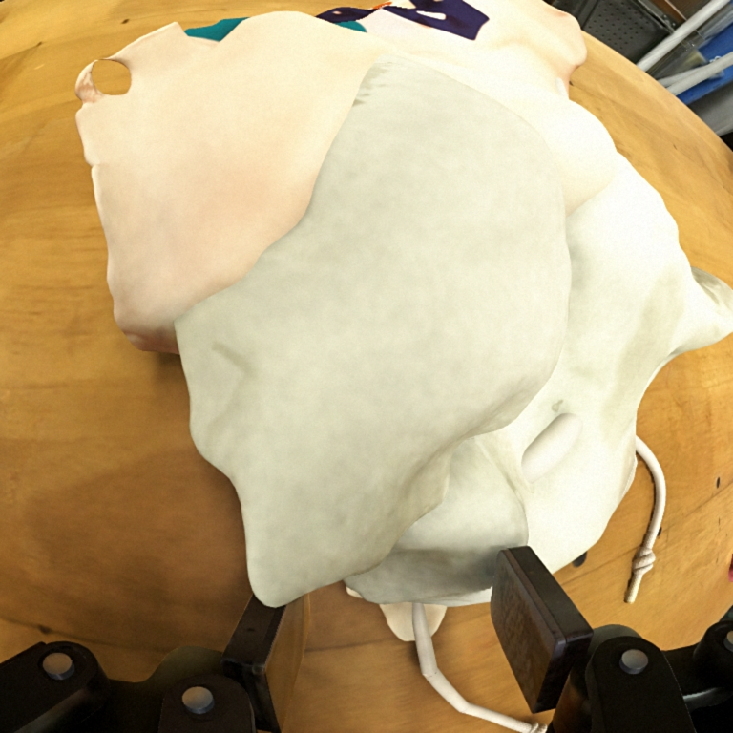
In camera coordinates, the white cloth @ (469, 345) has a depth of 0.047 meters.
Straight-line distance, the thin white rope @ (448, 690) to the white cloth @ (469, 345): 0.134 meters.
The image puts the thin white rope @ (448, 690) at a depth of 0.097 meters.
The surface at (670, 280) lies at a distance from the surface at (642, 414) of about 0.100 meters.
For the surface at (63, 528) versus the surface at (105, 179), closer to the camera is the surface at (105, 179).
